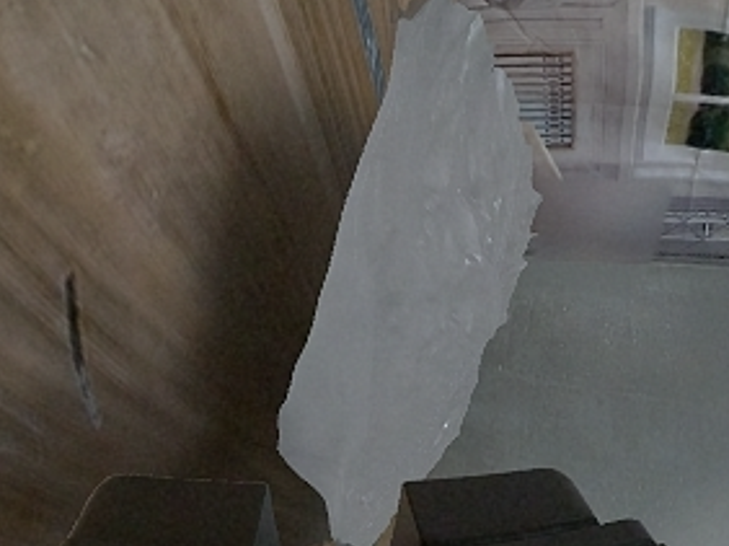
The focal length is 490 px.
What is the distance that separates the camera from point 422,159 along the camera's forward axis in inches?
5.57

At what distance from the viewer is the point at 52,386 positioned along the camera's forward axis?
8.6 cm

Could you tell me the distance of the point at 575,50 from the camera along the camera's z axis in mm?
461

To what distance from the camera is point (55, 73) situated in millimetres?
77

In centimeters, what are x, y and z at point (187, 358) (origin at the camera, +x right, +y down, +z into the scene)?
(-5.0, 2.4, 13.0)

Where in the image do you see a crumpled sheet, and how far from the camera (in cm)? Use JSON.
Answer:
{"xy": [404, 327], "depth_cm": 15.9}

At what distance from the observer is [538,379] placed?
2.242 ft

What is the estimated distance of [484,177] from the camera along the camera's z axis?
17.9 centimetres

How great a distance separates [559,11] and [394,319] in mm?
446

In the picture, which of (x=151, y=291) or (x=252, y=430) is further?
(x=252, y=430)

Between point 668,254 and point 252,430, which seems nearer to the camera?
point 252,430

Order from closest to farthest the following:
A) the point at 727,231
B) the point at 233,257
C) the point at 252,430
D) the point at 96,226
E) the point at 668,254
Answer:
the point at 96,226 → the point at 233,257 → the point at 252,430 → the point at 727,231 → the point at 668,254

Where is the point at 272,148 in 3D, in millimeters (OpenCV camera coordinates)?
(-31, -42, 159)

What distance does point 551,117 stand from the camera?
548 mm

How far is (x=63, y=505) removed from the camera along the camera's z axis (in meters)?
0.088

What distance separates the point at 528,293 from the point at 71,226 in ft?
2.527

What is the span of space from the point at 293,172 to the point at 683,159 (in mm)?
575

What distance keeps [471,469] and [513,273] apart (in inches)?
16.31
